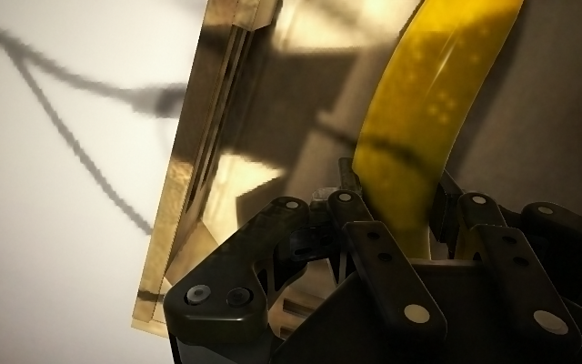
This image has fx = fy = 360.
Input: Depth of the spot at [14, 63] from the viewer?
Output: Roughly 0.166 m.
Input: Depth reading at the spot at [181, 257]?
Output: I'd estimate 0.162 m.
Input: how far away is the spot at [410, 209] from the spot at [348, 185]
Output: Best guess: 0.026 m.
Input: How do the spot at [98, 126] and the spot at [349, 31] compare, which is closer to the camera?
Output: The spot at [349, 31], by the look of it.
Input: Looking at this photo, what's the depth of the spot at [410, 209]?
Output: Close to 0.138 m.
Input: Find the real distance, not the image one, between the spot at [153, 25] and the spot at [14, 63].
Output: Roughly 0.071 m.
Input: What depth would a depth sensor at the camera report for the spot at [348, 185]?
Output: Close to 0.136 m.
Input: Along the viewing direction, how far away is the spot at [153, 25]?
Output: Roughly 0.154 m from the viewpoint.
